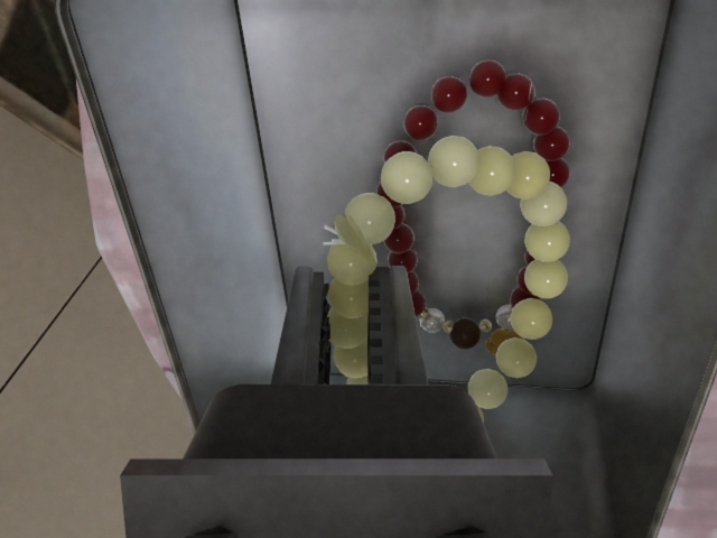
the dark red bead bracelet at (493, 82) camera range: 15 cm
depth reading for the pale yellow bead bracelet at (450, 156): 12 cm
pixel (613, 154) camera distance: 16 cm
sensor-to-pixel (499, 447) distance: 20 cm
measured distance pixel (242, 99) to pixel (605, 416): 13 cm
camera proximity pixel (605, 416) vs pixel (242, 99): pixel (242, 99)
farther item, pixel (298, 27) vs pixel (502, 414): pixel (502, 414)
